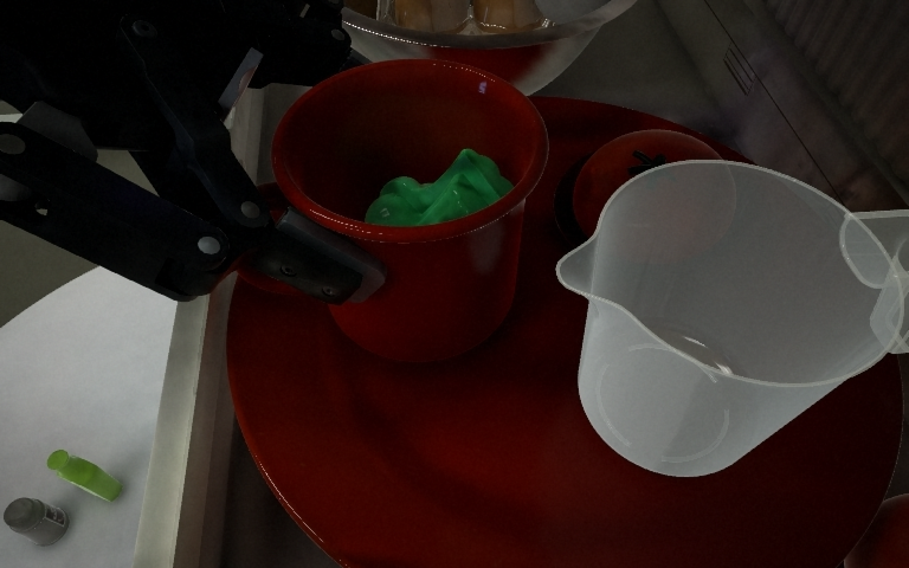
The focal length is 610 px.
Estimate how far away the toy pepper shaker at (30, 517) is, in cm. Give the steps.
Physical span ~ 7.6 cm
Edges: (7, 506), (64, 534)
Apparent span = sqrt((64 - 7)**2 + (534 - 506)**2) = 64 px
Distance = focal length * physical span / apparent span = 610 * 7.6 / 64 = 72.4 cm
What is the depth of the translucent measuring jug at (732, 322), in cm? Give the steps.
Physical span ~ 9.7 cm
Edges: (732, 160), (732, 463)
Apparent span = 463 - 160 = 303 px
Distance = focal length * physical span / apparent span = 610 * 9.7 / 303 = 19.5 cm
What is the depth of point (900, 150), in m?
0.252
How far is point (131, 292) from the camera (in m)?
0.940
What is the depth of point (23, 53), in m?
0.154
